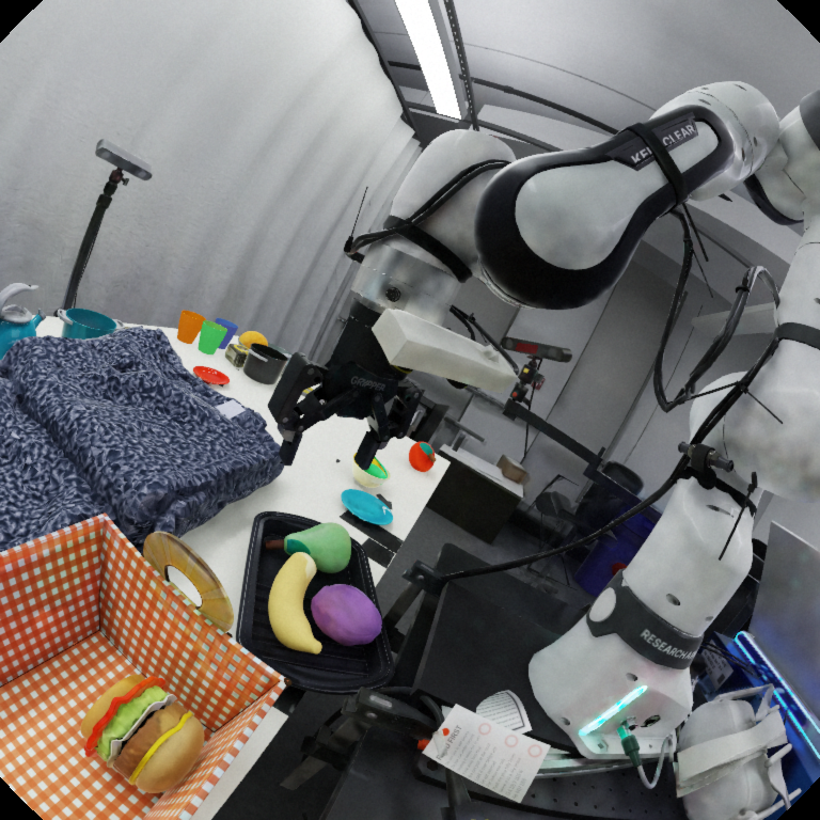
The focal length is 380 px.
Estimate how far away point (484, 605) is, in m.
0.406
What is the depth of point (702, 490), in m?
0.268
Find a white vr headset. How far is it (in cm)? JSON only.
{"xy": [693, 728], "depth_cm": 24.2}
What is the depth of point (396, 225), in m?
0.274
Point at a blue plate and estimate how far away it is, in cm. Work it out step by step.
Location: (371, 515)
Opposite edges: (341, 494), (392, 520)
Span in the image = √((392 - 341)² + (520 - 494)²) = 57 px
Real span ≈ 9.9 cm
Distance = focal length × real span / span in the image = 380 × 9.9 / 57 = 66.0 cm
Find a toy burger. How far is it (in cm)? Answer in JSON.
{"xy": [168, 746], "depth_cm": 11.4}
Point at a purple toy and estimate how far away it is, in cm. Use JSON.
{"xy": [343, 613], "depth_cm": 31.4}
